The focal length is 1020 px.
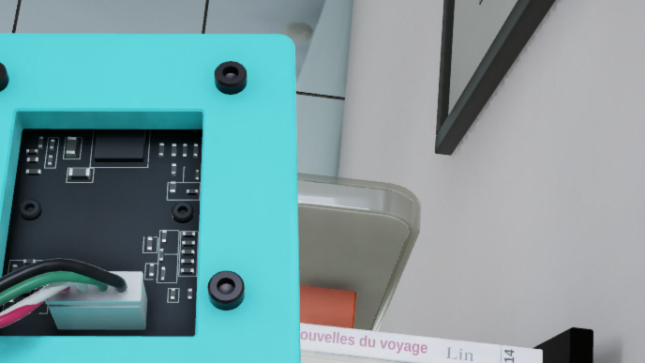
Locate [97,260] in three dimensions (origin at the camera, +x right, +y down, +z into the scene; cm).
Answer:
(-2.5, 0.9, 11.4)

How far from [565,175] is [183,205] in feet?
2.191

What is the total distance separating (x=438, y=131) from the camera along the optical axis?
3.835ft

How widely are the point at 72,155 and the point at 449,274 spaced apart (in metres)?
1.010

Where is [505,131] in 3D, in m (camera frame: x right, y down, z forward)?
(0.167, -0.045, 0.947)

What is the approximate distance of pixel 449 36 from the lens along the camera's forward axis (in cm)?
119.8

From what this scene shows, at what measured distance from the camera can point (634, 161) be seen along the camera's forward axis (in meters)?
0.629

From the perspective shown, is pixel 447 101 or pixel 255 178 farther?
pixel 447 101

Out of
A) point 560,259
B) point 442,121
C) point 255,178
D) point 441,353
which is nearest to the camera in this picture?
point 255,178

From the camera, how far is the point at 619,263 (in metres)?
0.631

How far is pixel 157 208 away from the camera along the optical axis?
0.386 feet

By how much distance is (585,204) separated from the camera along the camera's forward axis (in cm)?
70.6

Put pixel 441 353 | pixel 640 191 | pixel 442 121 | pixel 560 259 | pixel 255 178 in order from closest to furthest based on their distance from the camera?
pixel 255 178
pixel 441 353
pixel 640 191
pixel 560 259
pixel 442 121

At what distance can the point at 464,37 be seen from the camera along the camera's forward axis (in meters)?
1.129

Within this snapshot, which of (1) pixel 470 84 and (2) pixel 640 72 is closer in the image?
(2) pixel 640 72

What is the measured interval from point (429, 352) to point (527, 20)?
594mm

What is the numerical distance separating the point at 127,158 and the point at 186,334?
0.024 m

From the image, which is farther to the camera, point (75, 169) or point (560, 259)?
point (560, 259)

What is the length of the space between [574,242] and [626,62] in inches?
5.16

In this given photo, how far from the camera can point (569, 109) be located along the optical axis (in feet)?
2.520

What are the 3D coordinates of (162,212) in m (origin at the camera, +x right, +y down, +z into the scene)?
(-0.019, 0.004, 0.117)

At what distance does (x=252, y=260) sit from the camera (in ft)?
0.351

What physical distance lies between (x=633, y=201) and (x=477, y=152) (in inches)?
16.98
